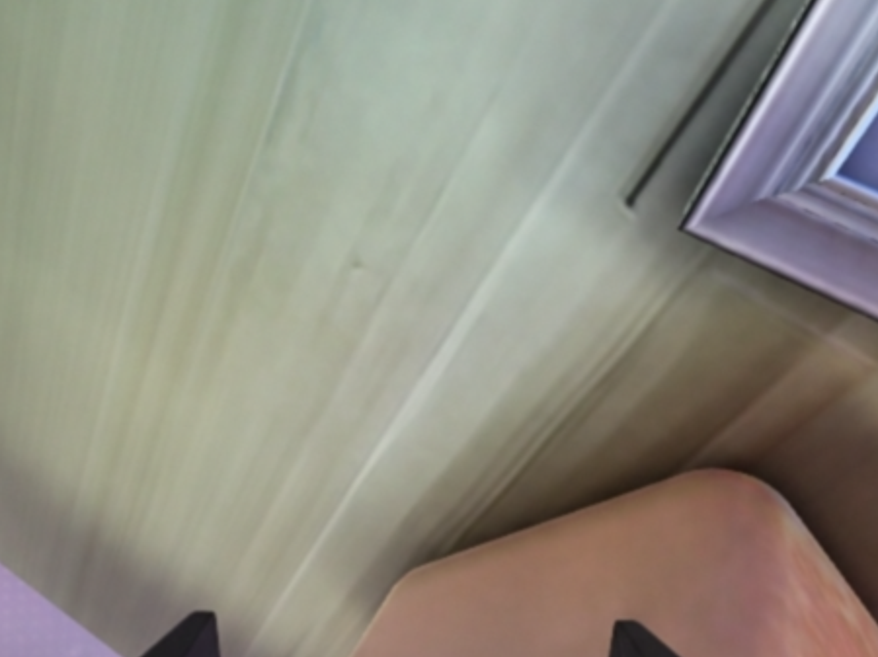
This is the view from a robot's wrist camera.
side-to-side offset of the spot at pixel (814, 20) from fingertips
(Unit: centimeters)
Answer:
8.7 cm to the right
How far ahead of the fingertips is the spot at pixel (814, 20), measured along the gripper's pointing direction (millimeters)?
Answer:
104 mm
